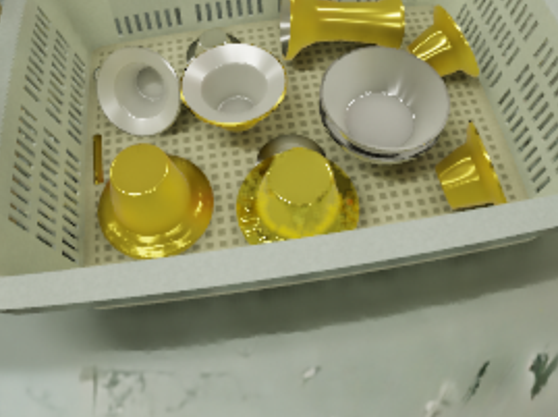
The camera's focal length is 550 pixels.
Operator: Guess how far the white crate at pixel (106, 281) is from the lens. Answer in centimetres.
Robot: 31.5 centimetres
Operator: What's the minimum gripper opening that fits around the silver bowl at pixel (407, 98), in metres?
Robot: 0.115 metres
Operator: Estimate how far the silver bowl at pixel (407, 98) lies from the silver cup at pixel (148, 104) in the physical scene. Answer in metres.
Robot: 0.249 metres
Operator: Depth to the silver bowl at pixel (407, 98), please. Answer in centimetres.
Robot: 49.4 centimetres
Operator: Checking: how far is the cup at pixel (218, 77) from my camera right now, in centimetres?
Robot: 51.1 centimetres
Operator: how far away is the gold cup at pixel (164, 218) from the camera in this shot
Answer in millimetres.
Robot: 439 millimetres
